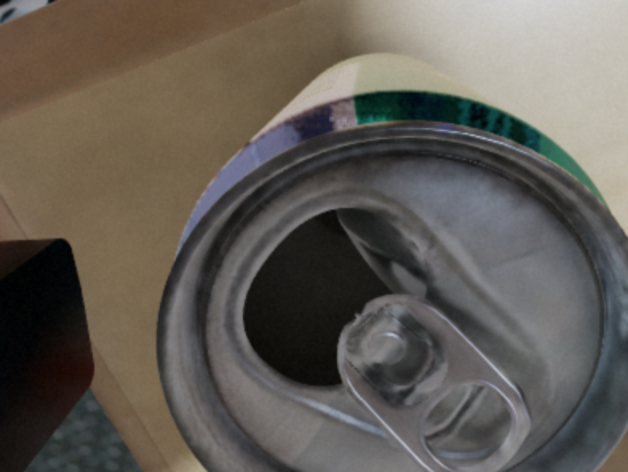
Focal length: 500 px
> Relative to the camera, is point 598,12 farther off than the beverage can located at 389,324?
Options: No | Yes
Yes
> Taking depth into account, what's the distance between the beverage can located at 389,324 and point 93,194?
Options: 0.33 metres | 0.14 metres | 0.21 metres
0.14 metres
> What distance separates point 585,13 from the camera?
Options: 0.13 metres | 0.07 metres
0.13 metres
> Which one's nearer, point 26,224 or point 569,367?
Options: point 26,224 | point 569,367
point 569,367
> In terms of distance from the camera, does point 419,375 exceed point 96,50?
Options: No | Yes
No
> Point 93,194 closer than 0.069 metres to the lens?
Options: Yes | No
No
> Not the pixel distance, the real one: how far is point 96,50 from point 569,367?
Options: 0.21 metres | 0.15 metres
0.15 metres
